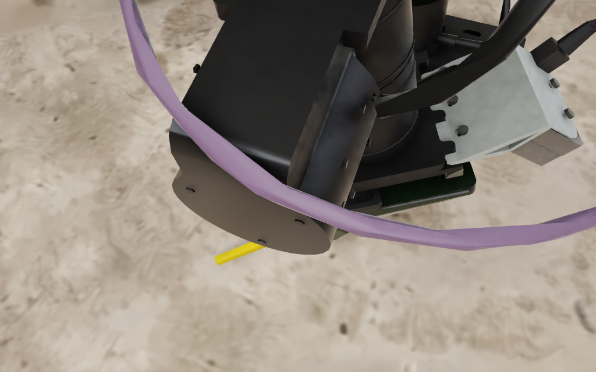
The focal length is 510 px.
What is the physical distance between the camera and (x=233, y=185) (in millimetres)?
149

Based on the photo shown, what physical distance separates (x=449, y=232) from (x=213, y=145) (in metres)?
0.065

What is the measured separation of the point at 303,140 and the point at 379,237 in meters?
0.033

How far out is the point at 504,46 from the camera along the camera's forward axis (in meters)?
0.131

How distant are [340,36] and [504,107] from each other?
13.9 centimetres

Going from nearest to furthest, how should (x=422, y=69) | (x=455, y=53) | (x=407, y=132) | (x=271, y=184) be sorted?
(x=271, y=184)
(x=407, y=132)
(x=422, y=69)
(x=455, y=53)

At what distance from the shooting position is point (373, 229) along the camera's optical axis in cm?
13.0

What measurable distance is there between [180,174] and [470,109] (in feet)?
0.546

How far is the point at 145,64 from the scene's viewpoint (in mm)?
127

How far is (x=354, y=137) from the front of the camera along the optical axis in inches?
6.62

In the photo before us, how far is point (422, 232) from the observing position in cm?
13.3

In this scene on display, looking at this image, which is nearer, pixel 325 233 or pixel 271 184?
pixel 271 184

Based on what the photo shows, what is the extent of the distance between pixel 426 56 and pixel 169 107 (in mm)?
199

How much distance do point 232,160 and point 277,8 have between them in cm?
5.5

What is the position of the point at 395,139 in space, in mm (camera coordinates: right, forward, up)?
(48, 251, 23)

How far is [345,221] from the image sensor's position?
13.0cm

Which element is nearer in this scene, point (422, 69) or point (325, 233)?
point (325, 233)

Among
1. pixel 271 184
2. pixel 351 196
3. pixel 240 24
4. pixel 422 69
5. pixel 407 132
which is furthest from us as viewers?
pixel 422 69

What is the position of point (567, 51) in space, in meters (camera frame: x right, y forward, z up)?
(0.138, 0.262, 0.069)

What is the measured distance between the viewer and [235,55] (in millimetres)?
147

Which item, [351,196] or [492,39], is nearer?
[492,39]

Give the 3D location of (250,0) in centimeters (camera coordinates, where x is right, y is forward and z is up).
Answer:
(-1.4, 15.6, 5.7)

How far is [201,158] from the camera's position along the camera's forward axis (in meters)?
0.140
